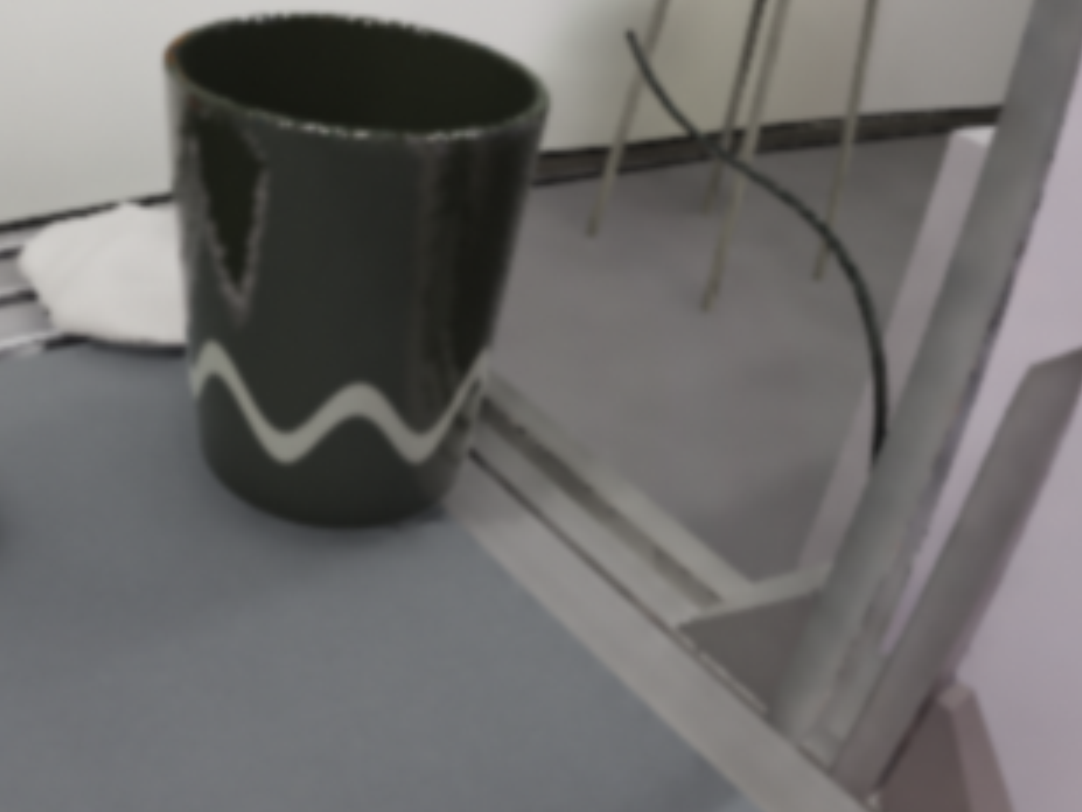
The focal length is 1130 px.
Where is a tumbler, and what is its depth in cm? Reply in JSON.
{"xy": [292, 194], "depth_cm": 19.8}
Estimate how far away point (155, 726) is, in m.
0.192
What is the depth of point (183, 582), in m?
0.227
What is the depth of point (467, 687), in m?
0.215
